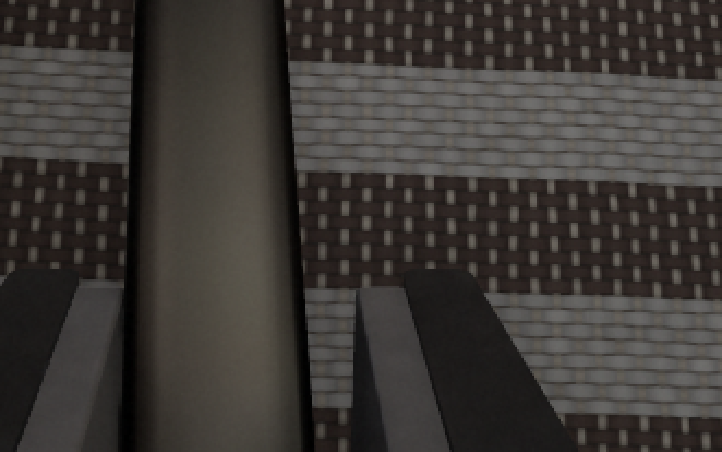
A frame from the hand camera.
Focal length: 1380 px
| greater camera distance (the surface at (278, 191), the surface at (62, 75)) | the surface at (62, 75) |
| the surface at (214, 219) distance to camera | 8.5 centimetres |
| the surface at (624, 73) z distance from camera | 13.9 centimetres |
